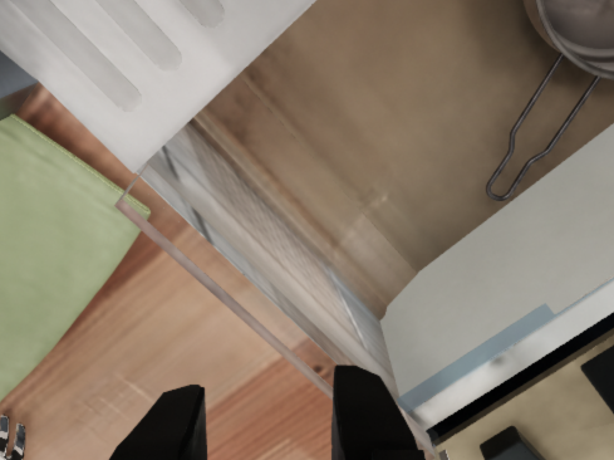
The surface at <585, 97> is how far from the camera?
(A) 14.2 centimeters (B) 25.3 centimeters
B
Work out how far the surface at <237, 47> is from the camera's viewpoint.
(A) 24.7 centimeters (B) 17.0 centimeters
B
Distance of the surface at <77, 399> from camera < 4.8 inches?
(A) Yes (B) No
B
